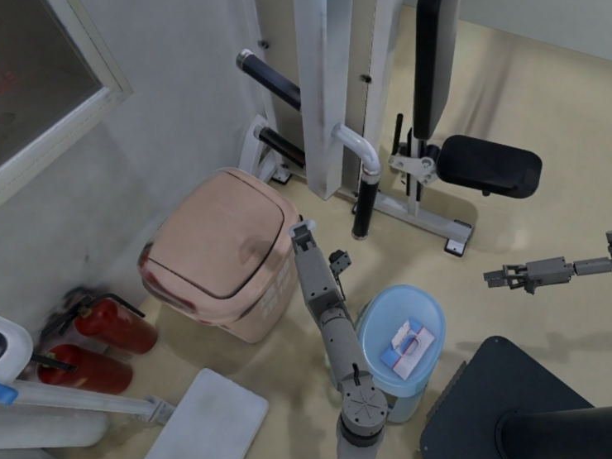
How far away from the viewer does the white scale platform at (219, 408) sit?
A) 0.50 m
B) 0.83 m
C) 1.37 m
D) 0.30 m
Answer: C
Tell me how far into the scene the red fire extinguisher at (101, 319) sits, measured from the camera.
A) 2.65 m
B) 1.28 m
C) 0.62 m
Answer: B
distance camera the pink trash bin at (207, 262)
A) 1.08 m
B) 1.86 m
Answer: A
